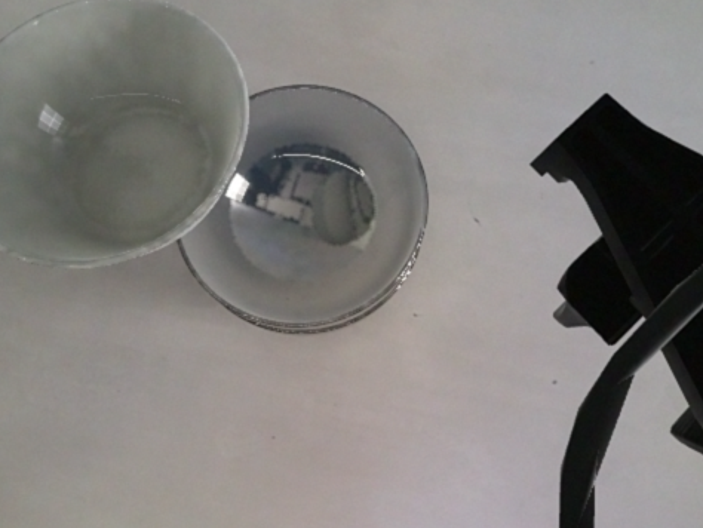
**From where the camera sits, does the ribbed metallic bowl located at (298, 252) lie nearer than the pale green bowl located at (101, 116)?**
No.

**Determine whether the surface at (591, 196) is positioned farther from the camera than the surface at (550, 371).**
No.

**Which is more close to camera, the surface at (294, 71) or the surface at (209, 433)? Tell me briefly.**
I'd say the surface at (209, 433).

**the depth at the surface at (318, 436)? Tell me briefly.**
Estimated at 37.8 centimeters.

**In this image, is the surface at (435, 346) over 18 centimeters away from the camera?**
Yes.

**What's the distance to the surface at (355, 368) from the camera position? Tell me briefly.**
Somewhere near 38.9 centimeters.

